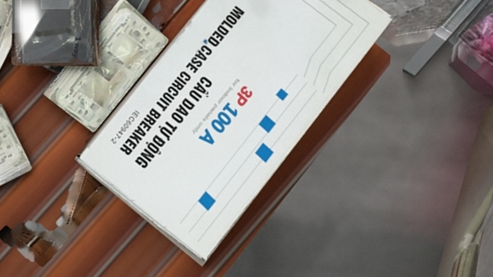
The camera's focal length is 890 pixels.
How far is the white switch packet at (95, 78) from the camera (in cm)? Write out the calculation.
Actual size ≈ 12.6 cm
Opposite edges: (68, 112), (145, 18)
Size in the image = √((145 − 68)² + (112 − 18)²) = 122 px
Distance from the camera = focal length × actual size ÷ size in the image = 890 × 12.6 ÷ 122 = 91.9 cm
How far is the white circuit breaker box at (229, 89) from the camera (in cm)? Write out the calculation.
Actual size ≈ 15.4 cm
Opposite edges: (169, 43), (297, 141)
Size in the image = √((297 − 169)² + (141 − 43)²) = 161 px
Distance from the camera = focal length × actual size ÷ size in the image = 890 × 15.4 ÷ 161 = 85.1 cm
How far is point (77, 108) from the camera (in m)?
0.93
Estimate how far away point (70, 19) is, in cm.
90.7
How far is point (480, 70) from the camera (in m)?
1.40
